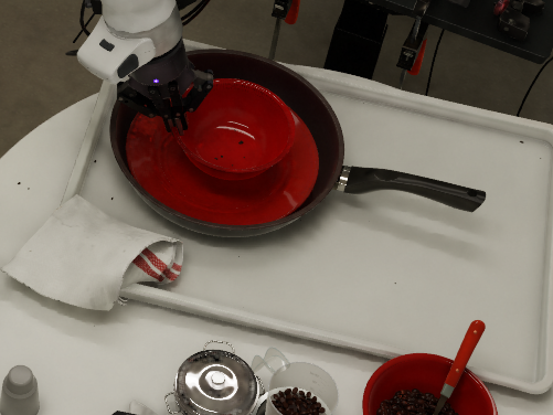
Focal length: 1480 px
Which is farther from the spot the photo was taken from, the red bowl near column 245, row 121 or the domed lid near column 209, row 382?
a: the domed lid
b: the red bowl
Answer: b
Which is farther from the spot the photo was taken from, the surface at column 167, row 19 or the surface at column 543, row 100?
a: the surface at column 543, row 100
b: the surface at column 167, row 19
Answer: a
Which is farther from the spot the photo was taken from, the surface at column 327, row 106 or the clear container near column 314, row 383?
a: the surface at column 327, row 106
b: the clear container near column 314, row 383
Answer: a
